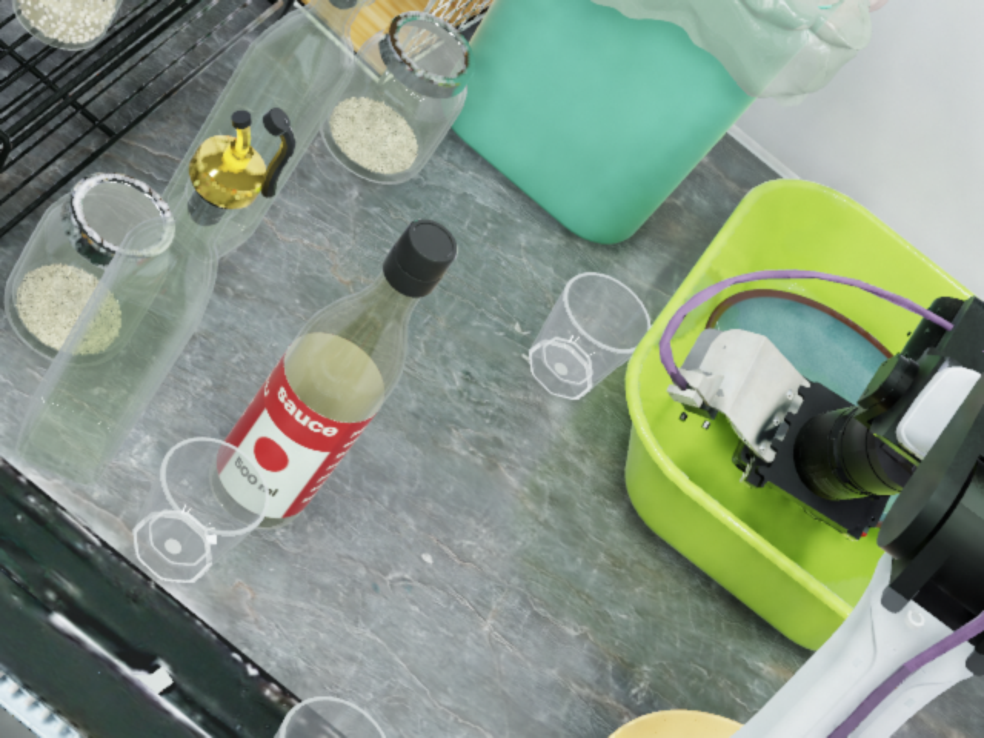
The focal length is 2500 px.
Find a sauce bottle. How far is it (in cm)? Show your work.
Position in the image: (342, 375)
Opposite edges: (275, 367), (361, 431)
Size in the image = sqrt((361 - 275)**2 + (431 - 367)**2) = 107 px
Real size ~ 6.2 cm
Distance from the camera = focal length * real size / size in the image = 2500 * 6.2 / 107 = 144.9 cm
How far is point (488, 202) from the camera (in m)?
1.77
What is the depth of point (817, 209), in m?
1.83
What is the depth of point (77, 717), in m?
1.36
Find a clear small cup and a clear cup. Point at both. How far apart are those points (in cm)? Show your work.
Clear small cup: at (583, 342), depth ~ 163.4 cm
Clear cup: at (188, 509), depth ~ 146.4 cm
Offset across the image ~ 25.8 cm
Depth offset = 163.4 - 146.4 = 17.0 cm
Straight-line distance = sqrt(offset across the image**2 + depth offset**2) = sqrt(25.8**2 + 17.0**2) = 30.9 cm
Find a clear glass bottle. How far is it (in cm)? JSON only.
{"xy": [126, 317], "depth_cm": 134.3}
